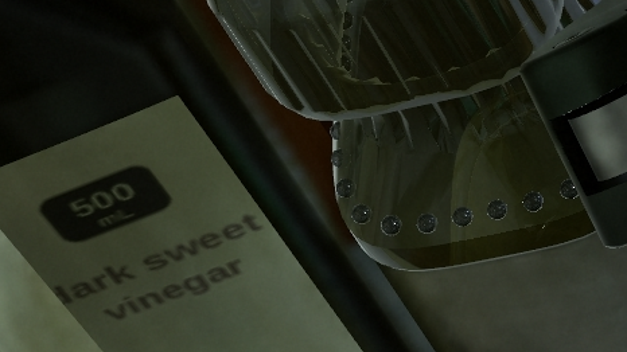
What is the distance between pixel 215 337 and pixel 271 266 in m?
0.021

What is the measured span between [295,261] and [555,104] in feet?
0.493

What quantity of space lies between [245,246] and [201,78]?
1.69 inches

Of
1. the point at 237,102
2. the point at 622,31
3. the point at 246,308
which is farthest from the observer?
the point at 246,308

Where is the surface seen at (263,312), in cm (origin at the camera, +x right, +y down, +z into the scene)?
(-0.9, 2.4, 55.4)

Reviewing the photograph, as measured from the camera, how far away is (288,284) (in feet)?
1.802

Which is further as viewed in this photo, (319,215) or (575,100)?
(319,215)

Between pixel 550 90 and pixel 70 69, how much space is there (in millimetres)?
118

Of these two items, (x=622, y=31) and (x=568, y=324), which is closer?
(x=622, y=31)

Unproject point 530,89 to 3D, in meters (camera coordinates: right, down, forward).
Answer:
(0.028, -0.011, 0.403)

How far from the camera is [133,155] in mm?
514

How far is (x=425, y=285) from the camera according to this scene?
0.563m

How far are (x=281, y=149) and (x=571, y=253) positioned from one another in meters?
0.056

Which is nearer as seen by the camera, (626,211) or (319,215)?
(626,211)

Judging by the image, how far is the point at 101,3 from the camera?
19.37 inches

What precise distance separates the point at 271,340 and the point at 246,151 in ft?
0.169

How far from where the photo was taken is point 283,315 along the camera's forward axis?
55.6cm

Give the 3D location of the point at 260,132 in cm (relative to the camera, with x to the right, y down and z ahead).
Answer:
(-0.9, -0.7, 52.7)

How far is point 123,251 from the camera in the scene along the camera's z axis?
0.534 meters

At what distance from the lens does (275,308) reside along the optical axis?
1.818ft

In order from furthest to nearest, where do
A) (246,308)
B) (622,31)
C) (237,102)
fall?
(246,308), (237,102), (622,31)

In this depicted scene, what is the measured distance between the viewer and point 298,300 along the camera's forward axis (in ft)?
1.816

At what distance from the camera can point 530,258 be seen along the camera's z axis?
1.816 feet
